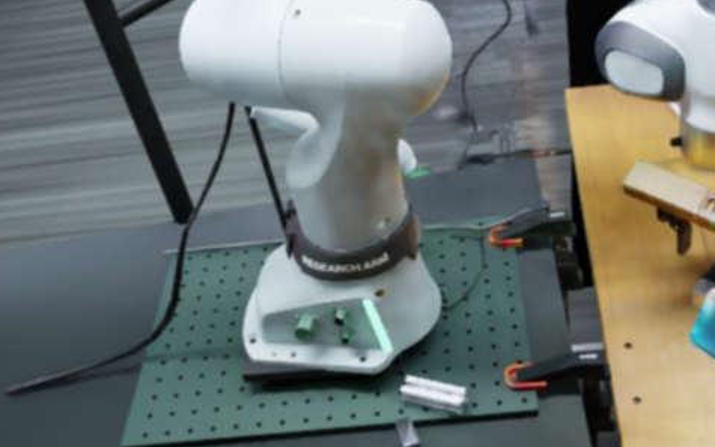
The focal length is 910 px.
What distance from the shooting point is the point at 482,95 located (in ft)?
9.397

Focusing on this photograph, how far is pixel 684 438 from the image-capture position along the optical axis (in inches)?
37.49

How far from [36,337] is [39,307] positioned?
0.184ft

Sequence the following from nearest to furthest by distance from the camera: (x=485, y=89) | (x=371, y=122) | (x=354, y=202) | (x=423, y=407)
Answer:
1. (x=371, y=122)
2. (x=354, y=202)
3. (x=423, y=407)
4. (x=485, y=89)

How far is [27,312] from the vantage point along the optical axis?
1.192 meters

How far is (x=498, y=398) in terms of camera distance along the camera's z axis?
0.932 meters

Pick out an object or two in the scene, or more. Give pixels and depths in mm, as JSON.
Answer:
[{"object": "aluminium extrusion offcut", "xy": [440, 396], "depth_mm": 921}]

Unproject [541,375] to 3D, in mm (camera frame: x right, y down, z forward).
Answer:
(187, 155, 923)

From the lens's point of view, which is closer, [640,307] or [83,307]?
[640,307]

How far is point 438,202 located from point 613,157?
0.301 m

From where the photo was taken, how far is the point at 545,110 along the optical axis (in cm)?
273.9

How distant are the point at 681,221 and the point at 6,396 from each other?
2.694 feet

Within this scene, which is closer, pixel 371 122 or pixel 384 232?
pixel 371 122

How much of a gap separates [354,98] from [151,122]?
19.30 inches

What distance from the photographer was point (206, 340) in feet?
3.522

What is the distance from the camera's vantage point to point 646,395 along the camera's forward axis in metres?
1.002

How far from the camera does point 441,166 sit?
2626 millimetres

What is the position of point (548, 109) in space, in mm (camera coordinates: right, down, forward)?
(579, -346, 2742)
